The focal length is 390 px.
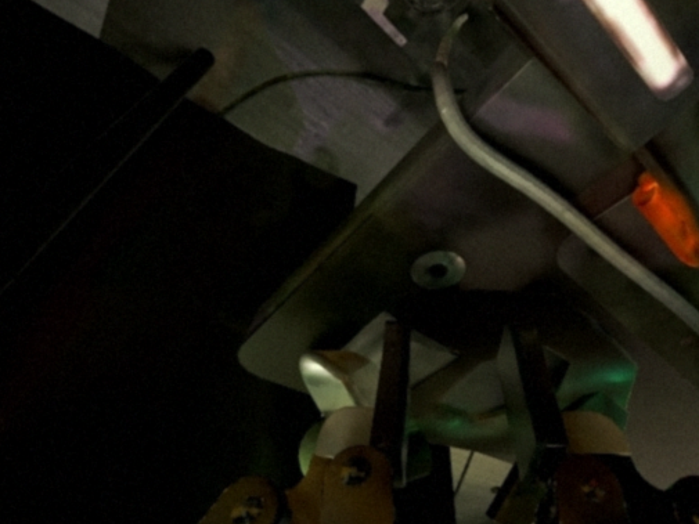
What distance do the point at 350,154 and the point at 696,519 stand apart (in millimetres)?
1044

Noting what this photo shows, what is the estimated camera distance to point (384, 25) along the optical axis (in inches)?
32.98

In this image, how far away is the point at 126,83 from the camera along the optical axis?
0.91m

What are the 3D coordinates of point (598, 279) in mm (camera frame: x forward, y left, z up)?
(116, -84, -6)

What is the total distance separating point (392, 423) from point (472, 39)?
834mm

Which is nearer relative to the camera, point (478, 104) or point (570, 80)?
point (570, 80)

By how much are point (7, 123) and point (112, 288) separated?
30.7cm

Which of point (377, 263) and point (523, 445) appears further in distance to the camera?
point (377, 263)

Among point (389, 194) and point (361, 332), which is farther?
point (361, 332)

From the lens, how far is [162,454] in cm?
52.0

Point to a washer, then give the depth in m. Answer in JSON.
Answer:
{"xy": [457, 263], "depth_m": 0.131}

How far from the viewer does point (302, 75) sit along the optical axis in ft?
3.02

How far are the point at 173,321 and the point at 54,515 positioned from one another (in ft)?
0.86

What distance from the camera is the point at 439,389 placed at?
0.19 meters

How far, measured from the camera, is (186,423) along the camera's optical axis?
0.55m

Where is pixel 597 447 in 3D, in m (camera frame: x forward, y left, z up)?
(0.070, -0.052, -0.039)

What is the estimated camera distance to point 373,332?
167 mm

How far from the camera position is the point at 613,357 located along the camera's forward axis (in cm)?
15.7
